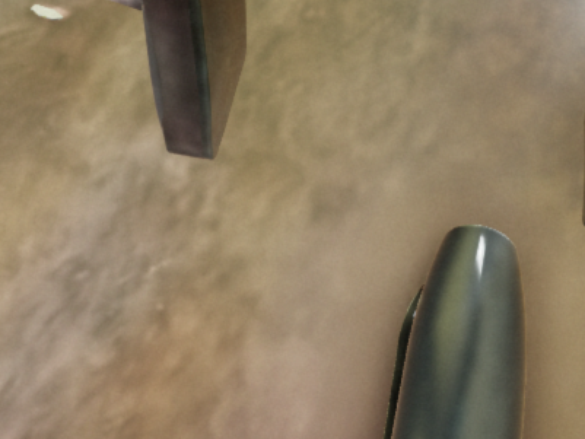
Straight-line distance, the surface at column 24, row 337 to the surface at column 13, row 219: 2.6 cm.
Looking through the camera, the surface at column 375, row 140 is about 18.7 cm away.
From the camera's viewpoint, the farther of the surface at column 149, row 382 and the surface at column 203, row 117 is the surface at column 149, row 382.
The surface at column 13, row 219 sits 17.6 cm from the camera.
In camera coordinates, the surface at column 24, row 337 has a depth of 16.2 cm.
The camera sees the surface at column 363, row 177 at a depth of 18.2 cm.
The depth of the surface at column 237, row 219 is 17.6 cm.
